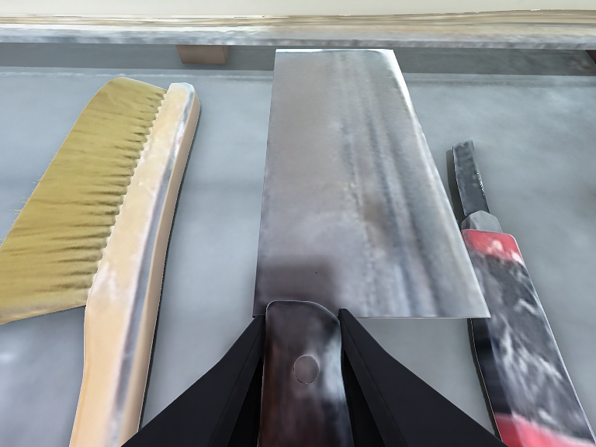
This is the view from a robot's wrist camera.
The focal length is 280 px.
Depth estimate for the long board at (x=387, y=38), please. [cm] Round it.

26 cm

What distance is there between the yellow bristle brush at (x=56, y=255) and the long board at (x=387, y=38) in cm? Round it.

31 cm

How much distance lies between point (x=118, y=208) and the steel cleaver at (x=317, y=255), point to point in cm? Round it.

15 cm

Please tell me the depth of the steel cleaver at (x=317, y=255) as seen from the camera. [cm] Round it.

12 cm

